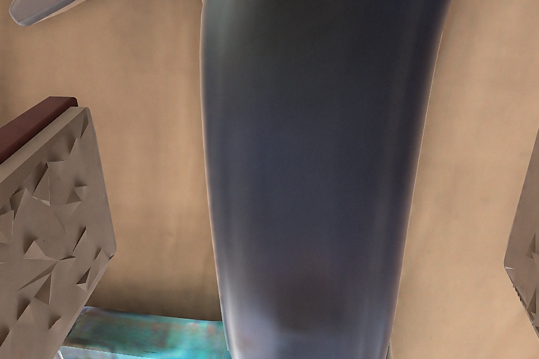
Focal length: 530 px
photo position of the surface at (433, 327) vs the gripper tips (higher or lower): Lower.
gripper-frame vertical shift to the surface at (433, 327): Down 7.0 cm.
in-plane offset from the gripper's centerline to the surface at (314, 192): Right 0.0 cm, then down 0.5 cm.
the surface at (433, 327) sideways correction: Right 3.4 cm.
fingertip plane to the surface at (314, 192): 0.9 cm.
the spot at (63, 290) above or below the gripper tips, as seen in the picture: Below.
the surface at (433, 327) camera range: 14.8 cm.
